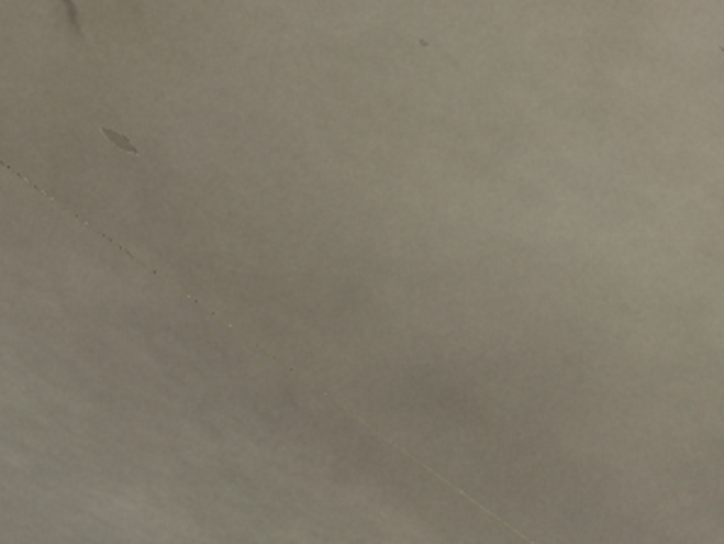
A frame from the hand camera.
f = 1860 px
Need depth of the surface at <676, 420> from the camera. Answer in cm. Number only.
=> 36.0
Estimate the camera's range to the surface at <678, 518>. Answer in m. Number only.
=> 0.393
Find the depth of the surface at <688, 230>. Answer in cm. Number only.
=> 30.8
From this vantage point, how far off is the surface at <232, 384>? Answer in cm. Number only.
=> 45.1
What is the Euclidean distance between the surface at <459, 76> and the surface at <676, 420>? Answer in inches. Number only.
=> 3.7
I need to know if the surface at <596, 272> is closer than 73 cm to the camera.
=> Yes.
